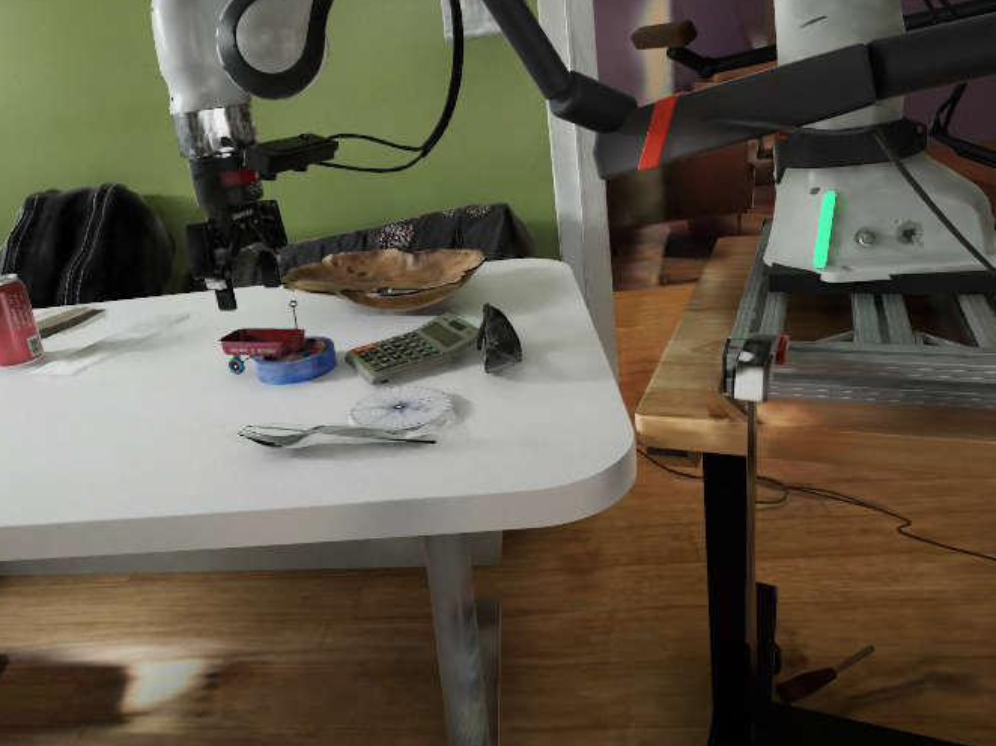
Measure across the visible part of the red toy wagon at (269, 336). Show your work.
Actual size ≈ 9.1 cm
Endpoints: (222, 350), (297, 329)
Apparent size = √((297 - 222)² + (350 - 329)²) = 78 px
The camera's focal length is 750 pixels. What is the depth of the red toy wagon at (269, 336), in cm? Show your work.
Depth = focal length · actual size / apparent size = 750 · 9.1 / 78 = 87.5 cm
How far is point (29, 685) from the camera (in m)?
1.508
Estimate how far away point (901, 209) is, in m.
0.711
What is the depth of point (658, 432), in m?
0.633
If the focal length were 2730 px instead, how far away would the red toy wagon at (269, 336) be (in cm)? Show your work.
Depth = focal length · actual size / apparent size = 2730 · 9.1 / 78 = 318.5 cm
